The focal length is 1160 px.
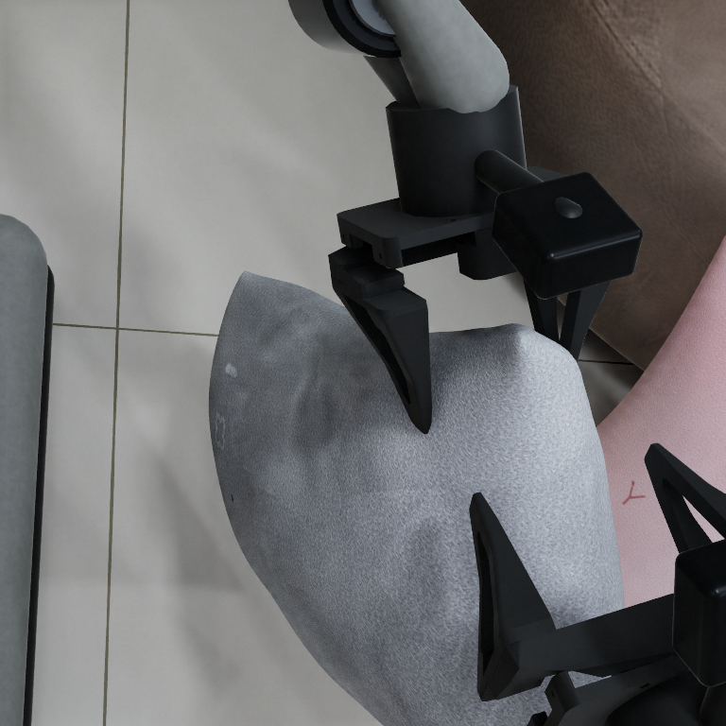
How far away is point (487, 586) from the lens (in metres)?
0.48

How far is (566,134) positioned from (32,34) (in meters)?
0.54

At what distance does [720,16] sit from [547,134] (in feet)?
0.61

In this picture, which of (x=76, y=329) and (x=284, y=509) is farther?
(x=76, y=329)

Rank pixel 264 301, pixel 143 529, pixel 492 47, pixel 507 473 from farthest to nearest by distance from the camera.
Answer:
pixel 143 529 → pixel 264 301 → pixel 507 473 → pixel 492 47

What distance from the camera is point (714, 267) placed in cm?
81.0

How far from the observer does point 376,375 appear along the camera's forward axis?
1.918ft

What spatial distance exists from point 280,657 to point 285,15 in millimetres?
657

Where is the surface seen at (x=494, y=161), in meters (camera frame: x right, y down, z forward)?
(0.053, -0.081, 0.469)

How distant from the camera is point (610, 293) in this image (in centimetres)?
104.4

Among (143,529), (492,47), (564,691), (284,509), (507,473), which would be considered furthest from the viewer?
(143,529)

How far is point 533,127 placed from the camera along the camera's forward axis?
38.20 inches

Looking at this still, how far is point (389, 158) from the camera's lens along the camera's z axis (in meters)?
1.19

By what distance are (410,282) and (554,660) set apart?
74.5 centimetres

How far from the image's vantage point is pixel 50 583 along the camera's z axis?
93.9cm

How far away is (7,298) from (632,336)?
0.56 meters

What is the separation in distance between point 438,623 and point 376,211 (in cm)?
19.5

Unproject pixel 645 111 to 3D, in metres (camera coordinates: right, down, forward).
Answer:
(0.205, -0.183, 0.847)

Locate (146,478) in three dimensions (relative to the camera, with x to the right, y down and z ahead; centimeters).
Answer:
(-18.5, 9.9, 99.3)

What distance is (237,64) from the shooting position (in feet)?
3.86

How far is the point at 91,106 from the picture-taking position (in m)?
1.11

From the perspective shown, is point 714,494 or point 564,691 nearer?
point 564,691

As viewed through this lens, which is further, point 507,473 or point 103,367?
point 103,367
